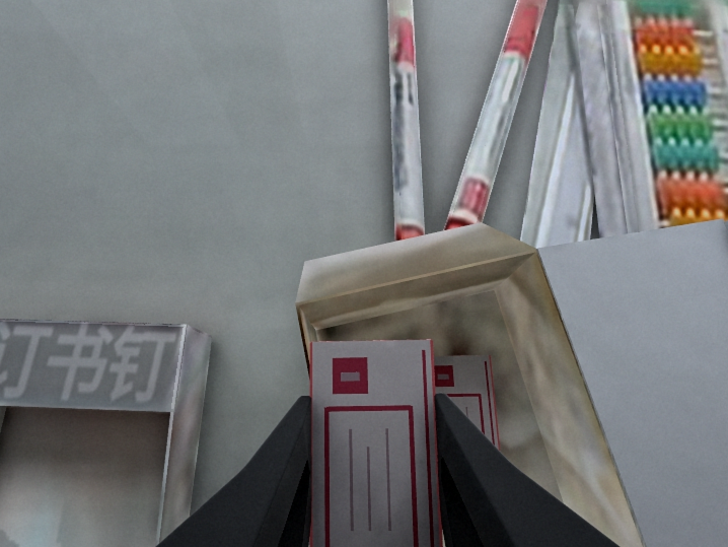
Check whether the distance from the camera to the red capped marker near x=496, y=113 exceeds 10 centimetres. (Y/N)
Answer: Y
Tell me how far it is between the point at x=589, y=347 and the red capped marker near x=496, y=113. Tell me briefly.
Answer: About 12.4 centimetres.
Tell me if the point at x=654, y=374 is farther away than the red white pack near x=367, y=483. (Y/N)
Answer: Y
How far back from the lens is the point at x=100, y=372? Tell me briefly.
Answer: Roughly 16.6 centimetres.
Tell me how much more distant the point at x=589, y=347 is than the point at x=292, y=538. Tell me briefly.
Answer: Roughly 5.5 centimetres.
